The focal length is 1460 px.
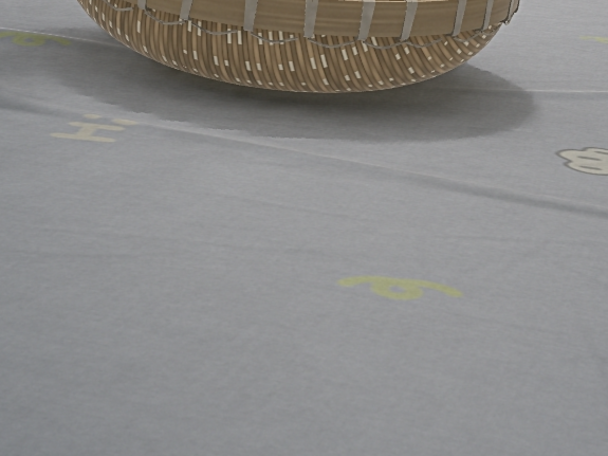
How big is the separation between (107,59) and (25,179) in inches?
9.90

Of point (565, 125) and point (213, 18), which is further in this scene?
point (565, 125)

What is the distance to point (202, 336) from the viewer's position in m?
0.487

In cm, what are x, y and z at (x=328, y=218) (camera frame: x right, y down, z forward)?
(1.0, -0.4, 62.1)

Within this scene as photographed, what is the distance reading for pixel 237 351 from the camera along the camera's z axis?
477 millimetres

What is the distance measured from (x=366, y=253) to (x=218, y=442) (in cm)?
18.2

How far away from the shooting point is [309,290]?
537mm

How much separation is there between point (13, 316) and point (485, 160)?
1.042ft

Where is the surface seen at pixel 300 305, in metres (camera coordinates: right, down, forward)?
(-0.001, 0.028, 0.522)

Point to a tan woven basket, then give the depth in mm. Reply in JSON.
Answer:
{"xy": [176, 4], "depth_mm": 770}

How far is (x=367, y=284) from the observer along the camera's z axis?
1.801 ft

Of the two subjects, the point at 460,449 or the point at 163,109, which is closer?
the point at 460,449

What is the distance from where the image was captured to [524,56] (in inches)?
39.90

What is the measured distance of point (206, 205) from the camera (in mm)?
622

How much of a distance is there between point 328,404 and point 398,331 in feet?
0.225

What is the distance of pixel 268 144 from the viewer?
724 mm

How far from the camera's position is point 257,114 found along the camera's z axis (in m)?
0.781
